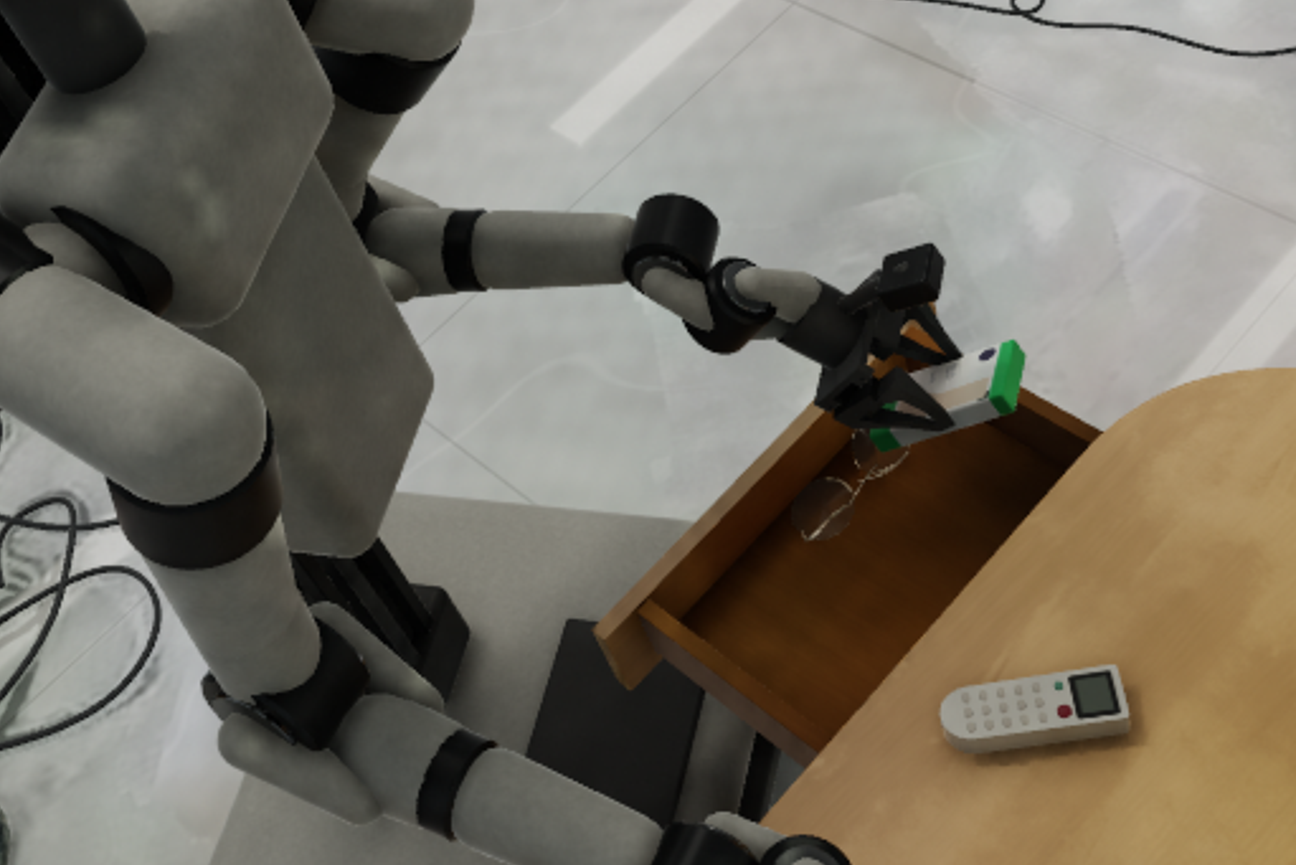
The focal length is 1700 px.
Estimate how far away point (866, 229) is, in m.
2.085
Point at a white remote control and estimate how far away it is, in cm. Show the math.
Position in the image: (1051, 703)
Endpoints: (941, 724), (1125, 697)
Size in pixels = √((1125 − 941)² + (724 − 697)²) = 186 px
Actual size ≈ 12.3 cm
Depth = focal length × actual size / size in pixels = 1700 × 12.3 / 186 = 112.4 cm
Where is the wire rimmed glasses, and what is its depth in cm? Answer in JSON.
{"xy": [825, 508], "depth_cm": 144.6}
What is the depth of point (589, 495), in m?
1.937
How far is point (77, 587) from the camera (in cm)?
203.8
